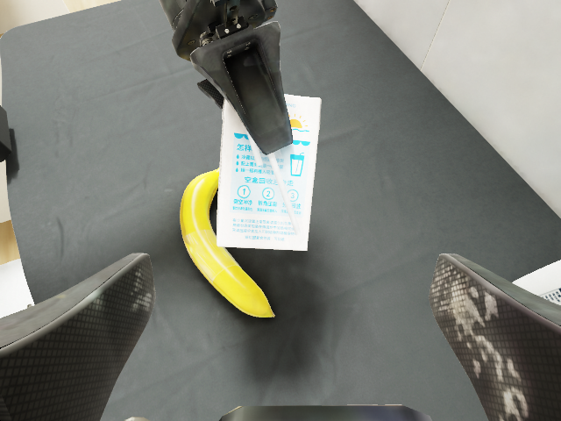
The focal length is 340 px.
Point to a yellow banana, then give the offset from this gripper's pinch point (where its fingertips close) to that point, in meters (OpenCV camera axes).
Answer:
(226, 275), offset (-0.057, 0.042, 0.211)

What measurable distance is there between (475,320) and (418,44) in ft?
1.74

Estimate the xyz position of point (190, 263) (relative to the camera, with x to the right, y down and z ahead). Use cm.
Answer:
(-10.1, 5.9, 38.1)

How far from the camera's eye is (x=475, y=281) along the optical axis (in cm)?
9.9

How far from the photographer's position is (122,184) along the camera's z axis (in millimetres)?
432

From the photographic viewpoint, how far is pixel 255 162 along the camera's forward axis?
0.23 meters

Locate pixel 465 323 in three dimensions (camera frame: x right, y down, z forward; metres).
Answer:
(0.056, 0.034, 0.103)

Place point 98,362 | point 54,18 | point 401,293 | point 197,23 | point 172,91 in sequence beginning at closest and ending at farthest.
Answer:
point 98,362, point 197,23, point 401,293, point 172,91, point 54,18

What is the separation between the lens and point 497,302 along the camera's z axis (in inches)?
3.54

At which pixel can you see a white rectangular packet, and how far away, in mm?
(257, 196), 230 mm

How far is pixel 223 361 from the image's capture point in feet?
1.09

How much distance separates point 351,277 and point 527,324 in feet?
0.97

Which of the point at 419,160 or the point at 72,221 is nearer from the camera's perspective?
the point at 72,221

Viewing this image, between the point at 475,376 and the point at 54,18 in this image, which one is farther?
the point at 54,18

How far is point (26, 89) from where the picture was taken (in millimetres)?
516

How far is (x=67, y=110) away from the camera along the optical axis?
1.619 feet

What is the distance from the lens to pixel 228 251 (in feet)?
1.27

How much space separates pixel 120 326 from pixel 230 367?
0.26 metres

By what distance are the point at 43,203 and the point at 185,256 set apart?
0.20 metres
